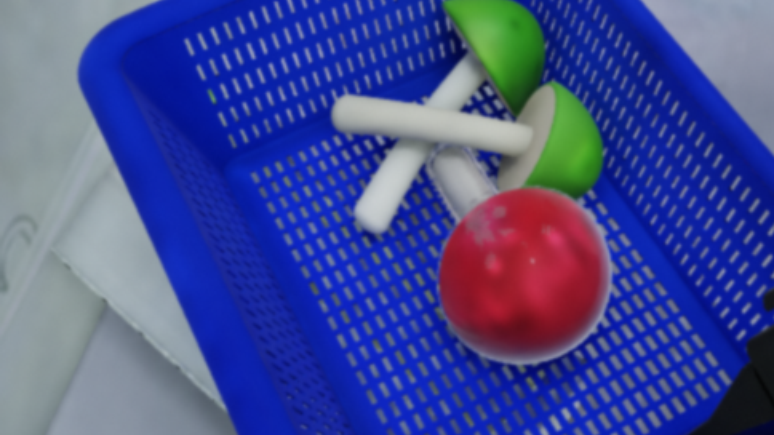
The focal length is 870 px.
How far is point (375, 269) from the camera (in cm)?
47.7
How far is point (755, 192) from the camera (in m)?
0.40
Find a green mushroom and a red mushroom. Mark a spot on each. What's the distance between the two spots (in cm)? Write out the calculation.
Green mushroom: pixel (517, 72), depth ≈ 47.8 cm
Red mushroom: pixel (517, 242), depth ≈ 40.1 cm
Offset in the image plane ≈ 9.5 cm
Depth offset = 47.8 − 40.1 = 7.7 cm
Straight-line distance = √(offset in the image plane² + depth offset²) = √(9.5² + 7.7²) = 12.2 cm
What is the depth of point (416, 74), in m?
0.54
